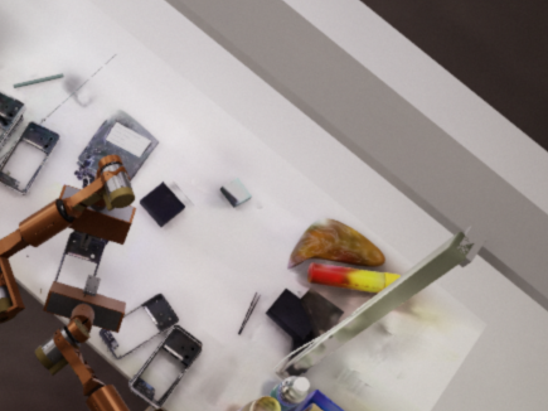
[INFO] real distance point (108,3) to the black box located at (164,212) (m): 0.6
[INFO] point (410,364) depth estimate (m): 2.4
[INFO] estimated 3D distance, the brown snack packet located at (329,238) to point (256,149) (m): 0.3
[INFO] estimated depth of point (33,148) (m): 2.3
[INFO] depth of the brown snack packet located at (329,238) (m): 2.4
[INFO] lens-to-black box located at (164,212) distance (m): 2.4
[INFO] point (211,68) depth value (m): 2.5
